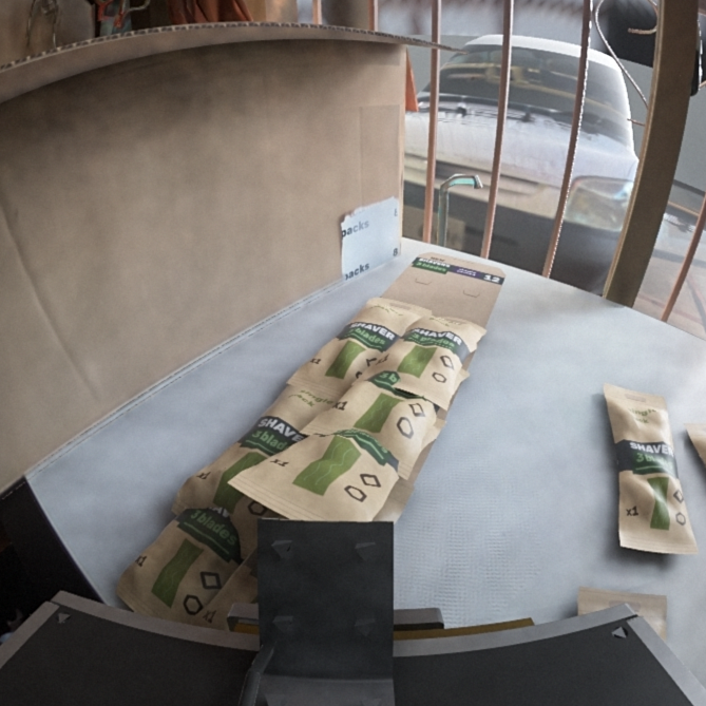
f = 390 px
The brown cardboard hanging strip located at (430, 286) has a depth from the camera of 423 millimetres.
The estimated depth of the large open brown cardboard box located at (93, 249) from the camera is 219 millimetres.
The camera sees the spot at (663, 450) at a depth of 216 millimetres.
Looking at the spot at (366, 617) and the spot at (665, 621), the one further back is the spot at (665, 621).
The spot at (367, 434) has a depth from the camera of 207 millimetres.
As the crow flies, the spot at (367, 434) to the brown cardboard hanging strip located at (430, 286) is 258 millimetres.
By my estimate, the spot at (177, 50) is 190 millimetres from the camera.
